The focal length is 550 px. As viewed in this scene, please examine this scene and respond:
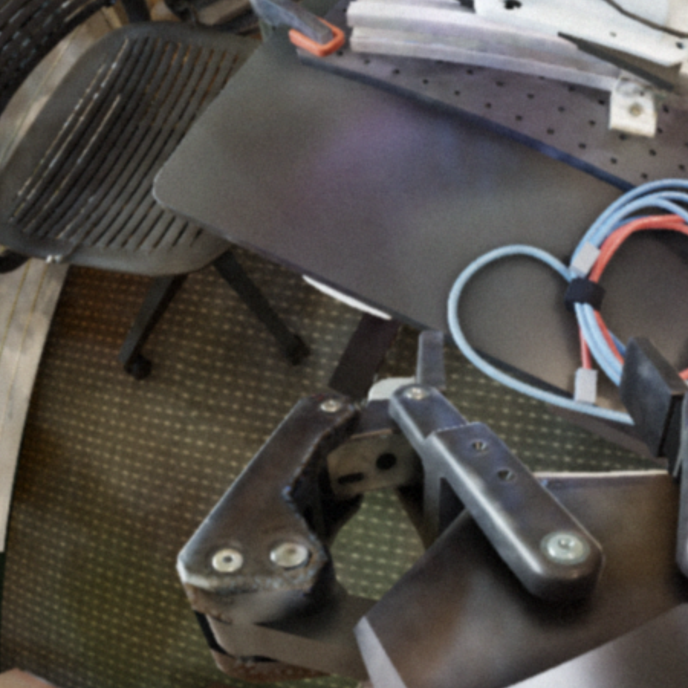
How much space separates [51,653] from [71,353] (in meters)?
0.677

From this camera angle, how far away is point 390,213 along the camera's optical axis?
0.365 meters

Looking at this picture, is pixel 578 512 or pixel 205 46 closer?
pixel 578 512

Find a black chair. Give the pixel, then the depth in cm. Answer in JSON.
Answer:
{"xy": [106, 167], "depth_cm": 77.0}

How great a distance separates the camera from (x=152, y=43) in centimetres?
80.2

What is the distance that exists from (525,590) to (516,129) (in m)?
0.361

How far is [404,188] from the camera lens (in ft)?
1.211

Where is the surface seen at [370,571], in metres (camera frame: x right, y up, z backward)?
(0.040, -0.422, -0.960)

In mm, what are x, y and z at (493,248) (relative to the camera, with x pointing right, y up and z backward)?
(98, 64, -349)

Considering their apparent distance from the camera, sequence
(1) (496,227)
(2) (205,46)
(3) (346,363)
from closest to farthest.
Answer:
(1) (496,227) → (2) (205,46) → (3) (346,363)

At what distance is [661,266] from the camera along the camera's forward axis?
33.1 cm

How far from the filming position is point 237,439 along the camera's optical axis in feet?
3.444

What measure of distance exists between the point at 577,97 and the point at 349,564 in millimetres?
872

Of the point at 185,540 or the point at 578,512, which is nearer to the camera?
the point at 578,512

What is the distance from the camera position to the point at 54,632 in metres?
0.996

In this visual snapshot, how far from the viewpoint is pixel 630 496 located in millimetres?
85

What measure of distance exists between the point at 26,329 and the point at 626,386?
107.6 centimetres

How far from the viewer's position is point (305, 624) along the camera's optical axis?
74 mm
